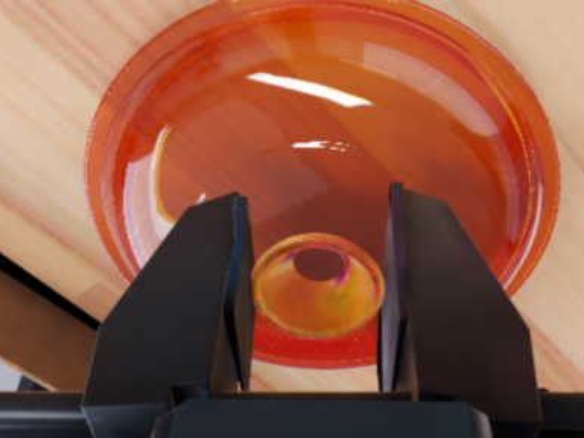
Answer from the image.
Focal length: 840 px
pixel column 539, row 26 camera range: 14.0 centimetres.
pixel column 6, row 387 camera range: 104.8 centimetres.
pixel column 338, row 429 camera range: 6.8 centimetres.
pixel column 31, row 414 camera range: 10.4 centimetres.
pixel column 160, row 400 camera range: 9.3 centimetres.
